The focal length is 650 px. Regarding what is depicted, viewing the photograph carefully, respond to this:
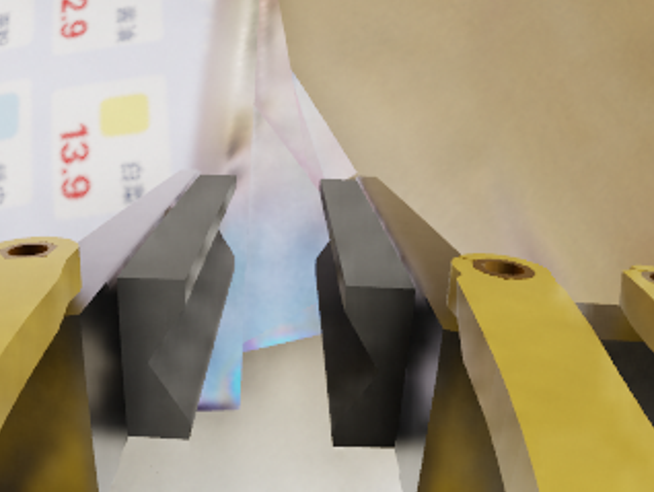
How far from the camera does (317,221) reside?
0.523ft

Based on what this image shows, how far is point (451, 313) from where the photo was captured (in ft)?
0.197

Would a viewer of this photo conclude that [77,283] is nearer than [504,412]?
No

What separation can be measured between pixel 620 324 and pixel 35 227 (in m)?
0.136

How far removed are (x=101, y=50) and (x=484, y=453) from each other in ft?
0.474

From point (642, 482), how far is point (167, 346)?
0.062m

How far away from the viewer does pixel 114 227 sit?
84mm

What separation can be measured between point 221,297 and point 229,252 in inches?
0.94

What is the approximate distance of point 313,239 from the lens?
0.158 m

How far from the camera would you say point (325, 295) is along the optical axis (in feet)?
0.369

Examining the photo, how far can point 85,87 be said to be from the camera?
15.8 cm

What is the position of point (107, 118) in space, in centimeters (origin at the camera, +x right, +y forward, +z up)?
(-5.5, 15.7, 3.3)

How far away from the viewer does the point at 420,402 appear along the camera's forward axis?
0.063 meters

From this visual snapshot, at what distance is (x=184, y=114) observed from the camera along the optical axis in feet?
0.522

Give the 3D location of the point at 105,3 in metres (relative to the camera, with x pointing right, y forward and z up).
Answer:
(-0.058, 0.163, 0.067)
